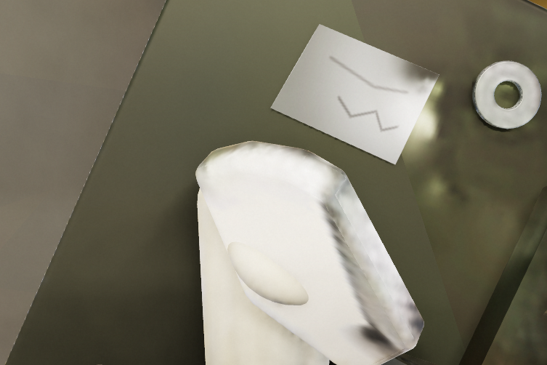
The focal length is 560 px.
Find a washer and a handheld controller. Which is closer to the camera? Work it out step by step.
Washer: at (491, 76), depth ≈ 16.3 cm
Handheld controller: at (349, 302), depth ≈ 10.2 cm
Comparison: 10.2 < 16.3
Closer to the camera: handheld controller
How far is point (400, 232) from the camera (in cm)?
16.7
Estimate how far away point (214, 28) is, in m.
0.162
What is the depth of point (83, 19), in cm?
113.1
